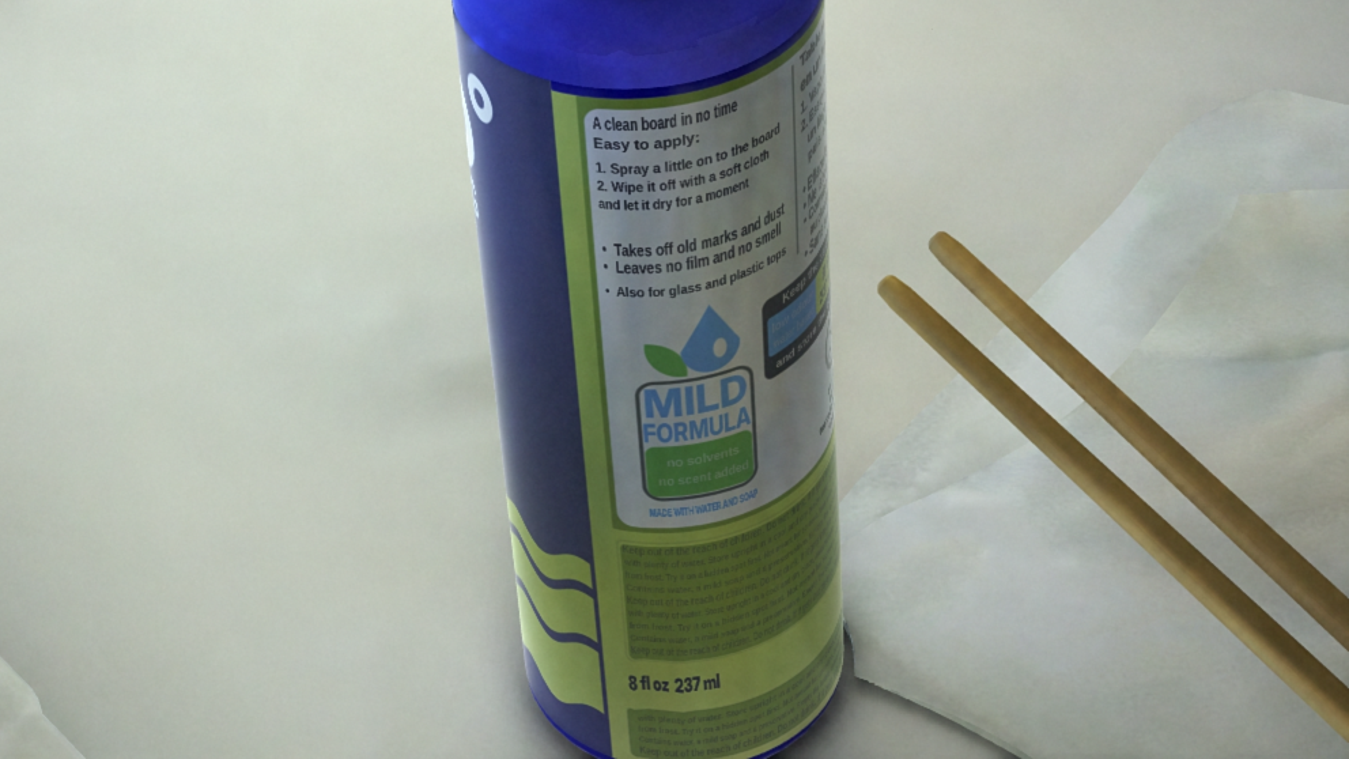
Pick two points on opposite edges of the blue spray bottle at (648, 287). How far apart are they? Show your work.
Actual span ≈ 4.9 cm
Edges: (484, 294), (830, 281)
Apparent span = √((830 − 484)² + (294 − 281)²) = 346 px
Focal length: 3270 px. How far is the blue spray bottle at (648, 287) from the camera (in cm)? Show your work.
Depth = focal length × actual span ÷ apparent span = 3270 × 4.9 ÷ 346 = 46.3 cm
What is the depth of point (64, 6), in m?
0.69
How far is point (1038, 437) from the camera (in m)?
0.43
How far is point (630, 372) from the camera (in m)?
0.45
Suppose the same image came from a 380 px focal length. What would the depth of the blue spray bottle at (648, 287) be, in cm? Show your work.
Depth = focal length × actual span ÷ apparent span = 380 × 4.9 ÷ 346 = 5.4 cm
